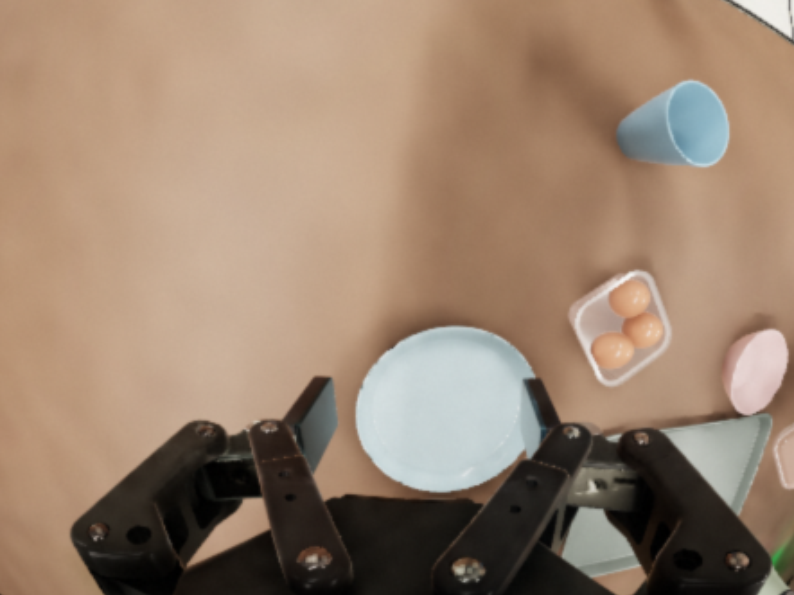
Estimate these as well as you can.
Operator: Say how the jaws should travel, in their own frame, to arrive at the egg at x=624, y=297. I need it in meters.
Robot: 0.179 right, 0.029 down, 0.259 forward
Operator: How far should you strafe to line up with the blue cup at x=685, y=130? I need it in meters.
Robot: 0.249 right
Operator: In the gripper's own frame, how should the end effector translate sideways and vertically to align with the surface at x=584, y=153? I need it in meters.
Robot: 0.145 right, 0.115 up
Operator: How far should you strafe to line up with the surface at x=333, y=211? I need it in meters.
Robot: 0.107 left
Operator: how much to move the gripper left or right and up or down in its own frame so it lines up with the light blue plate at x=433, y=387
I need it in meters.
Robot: 0.012 left, 0.120 down
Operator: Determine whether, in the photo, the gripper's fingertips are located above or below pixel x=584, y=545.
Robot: above
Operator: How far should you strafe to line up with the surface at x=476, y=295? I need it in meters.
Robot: 0.030 right
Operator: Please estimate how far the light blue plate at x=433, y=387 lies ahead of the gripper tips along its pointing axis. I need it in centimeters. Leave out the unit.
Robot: 25.0
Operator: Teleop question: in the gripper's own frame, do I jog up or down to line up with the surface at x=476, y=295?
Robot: down
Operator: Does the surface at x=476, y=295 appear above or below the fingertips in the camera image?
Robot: above
